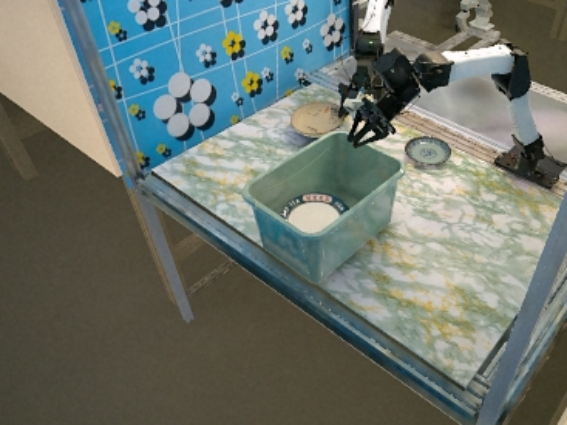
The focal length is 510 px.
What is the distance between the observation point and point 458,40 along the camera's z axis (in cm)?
222.0

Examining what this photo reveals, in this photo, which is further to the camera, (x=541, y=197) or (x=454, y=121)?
(x=454, y=121)

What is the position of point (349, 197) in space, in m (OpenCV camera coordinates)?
(0.189, -0.045, 1.473)

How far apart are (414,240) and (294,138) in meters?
0.583

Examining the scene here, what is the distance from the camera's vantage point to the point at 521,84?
119.4cm

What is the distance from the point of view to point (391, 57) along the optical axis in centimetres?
110.6

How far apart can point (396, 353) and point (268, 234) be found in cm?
41.9

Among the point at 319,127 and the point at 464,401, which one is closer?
the point at 464,401

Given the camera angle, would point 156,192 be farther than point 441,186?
Yes

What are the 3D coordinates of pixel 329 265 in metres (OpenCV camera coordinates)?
(0.111, 0.128, 1.246)

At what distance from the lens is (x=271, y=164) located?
1.613 metres

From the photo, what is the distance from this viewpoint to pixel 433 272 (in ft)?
4.075

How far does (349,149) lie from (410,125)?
1.413 feet

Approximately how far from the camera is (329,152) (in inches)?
55.03

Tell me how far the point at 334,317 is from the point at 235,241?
14.50 inches

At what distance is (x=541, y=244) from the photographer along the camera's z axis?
1.271 m

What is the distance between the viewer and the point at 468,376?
1031 millimetres
